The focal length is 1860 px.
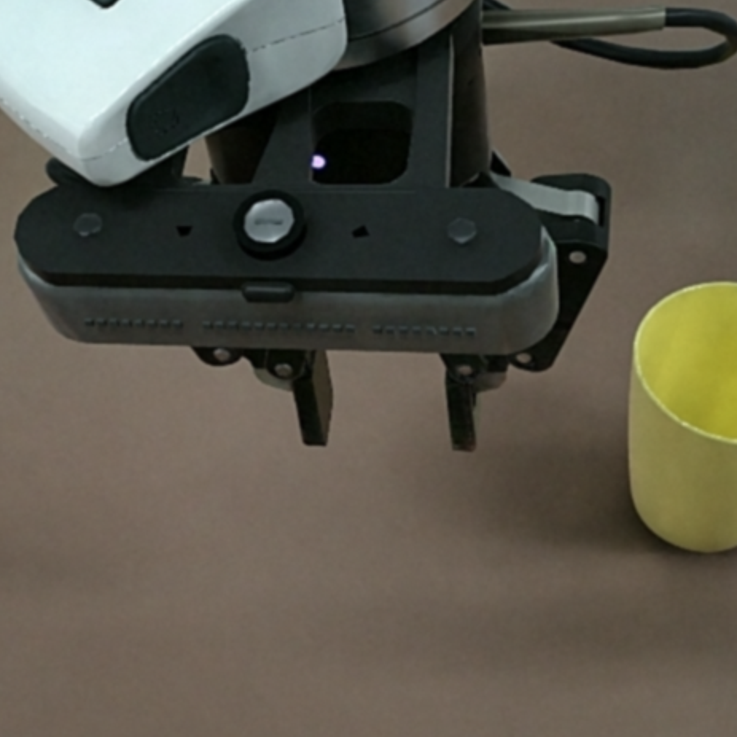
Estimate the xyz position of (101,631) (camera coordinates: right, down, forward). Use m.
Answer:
(-0.101, 0.099, 0.700)

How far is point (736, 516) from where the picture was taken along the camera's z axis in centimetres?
69.9

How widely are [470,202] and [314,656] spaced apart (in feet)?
1.068

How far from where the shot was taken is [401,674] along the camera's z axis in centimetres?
69.2

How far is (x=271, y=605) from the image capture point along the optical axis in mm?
709

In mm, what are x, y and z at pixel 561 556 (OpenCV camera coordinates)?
(75, 73, 728)

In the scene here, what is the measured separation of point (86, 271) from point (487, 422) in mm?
376

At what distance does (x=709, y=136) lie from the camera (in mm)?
879

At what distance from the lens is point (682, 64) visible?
20.46 inches

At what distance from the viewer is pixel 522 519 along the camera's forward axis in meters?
0.738

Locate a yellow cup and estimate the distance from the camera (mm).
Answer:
(698,435), 658 mm

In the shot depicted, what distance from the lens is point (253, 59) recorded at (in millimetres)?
409

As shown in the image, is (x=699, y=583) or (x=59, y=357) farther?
(x=59, y=357)

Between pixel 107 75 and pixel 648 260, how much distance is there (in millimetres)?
467

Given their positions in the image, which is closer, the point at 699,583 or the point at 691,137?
the point at 699,583

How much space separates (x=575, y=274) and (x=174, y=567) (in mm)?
266

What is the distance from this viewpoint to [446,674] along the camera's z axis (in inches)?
27.29

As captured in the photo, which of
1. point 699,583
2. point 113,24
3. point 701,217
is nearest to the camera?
point 113,24
